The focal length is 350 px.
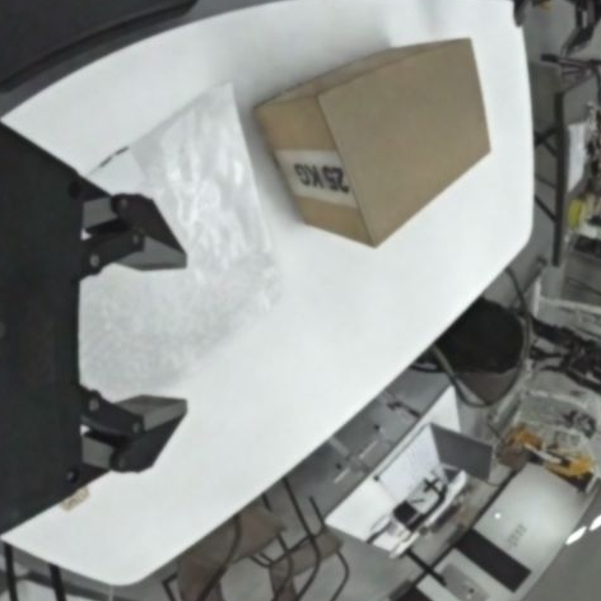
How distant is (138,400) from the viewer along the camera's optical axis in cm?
14.4

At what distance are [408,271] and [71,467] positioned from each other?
1.679 feet

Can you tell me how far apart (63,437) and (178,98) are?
0.290 metres

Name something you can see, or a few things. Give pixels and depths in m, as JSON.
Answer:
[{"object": "laptop", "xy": [432, 443], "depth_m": 1.100}, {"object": "brown cardboard box", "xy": [340, 181], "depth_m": 0.268}, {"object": "chair", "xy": [206, 565], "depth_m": 1.149}]

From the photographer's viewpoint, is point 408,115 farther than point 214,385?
No

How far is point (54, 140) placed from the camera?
21.8 cm

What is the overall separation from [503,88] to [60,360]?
0.732 meters

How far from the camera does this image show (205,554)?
43.82 inches

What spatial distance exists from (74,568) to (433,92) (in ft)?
2.509

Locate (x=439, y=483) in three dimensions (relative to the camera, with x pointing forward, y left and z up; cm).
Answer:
(140.7, -63.9, -85.8)

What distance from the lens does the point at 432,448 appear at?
112.1cm

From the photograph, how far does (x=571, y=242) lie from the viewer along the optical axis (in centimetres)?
117.9

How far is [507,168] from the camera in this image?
23.31 inches

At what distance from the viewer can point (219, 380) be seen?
39.9 centimetres

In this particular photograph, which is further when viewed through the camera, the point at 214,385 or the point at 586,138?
the point at 586,138

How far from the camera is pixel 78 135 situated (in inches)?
8.98

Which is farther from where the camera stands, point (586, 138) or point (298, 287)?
point (586, 138)

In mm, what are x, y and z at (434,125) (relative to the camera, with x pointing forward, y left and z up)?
(285, -121, 165)
